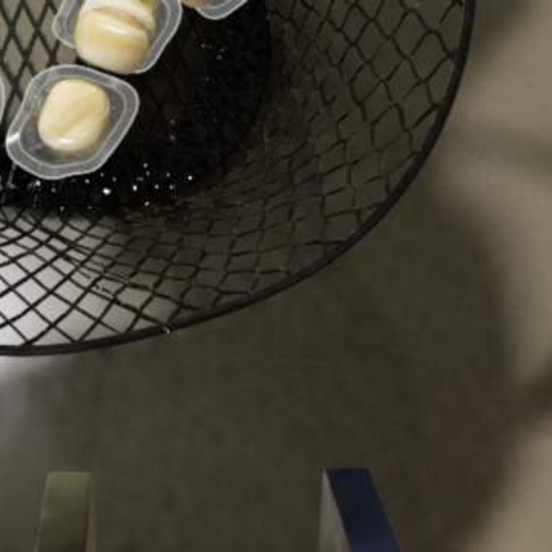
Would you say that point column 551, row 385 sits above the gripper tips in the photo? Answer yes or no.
Yes.
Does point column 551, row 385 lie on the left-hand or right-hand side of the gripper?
I'd say right.
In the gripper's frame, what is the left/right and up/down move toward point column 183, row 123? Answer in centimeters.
The alignment correction needed for point column 183, row 123 in the gripper's own frame is 0.4 cm to the right and 2.6 cm up.
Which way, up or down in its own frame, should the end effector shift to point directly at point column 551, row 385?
In the tool frame, the vertical direction toward point column 551, row 385 is down.
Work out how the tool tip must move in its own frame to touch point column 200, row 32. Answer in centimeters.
You'd move 1.0 cm to the right, 5.8 cm up and 21.5 cm forward.
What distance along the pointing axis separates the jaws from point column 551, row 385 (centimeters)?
Looks like 21.1 cm.
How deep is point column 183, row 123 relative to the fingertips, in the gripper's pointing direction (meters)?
Looks like 0.212 m.
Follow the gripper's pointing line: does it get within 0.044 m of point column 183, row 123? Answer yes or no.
Yes.
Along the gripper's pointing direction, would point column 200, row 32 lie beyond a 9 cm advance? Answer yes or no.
Yes.
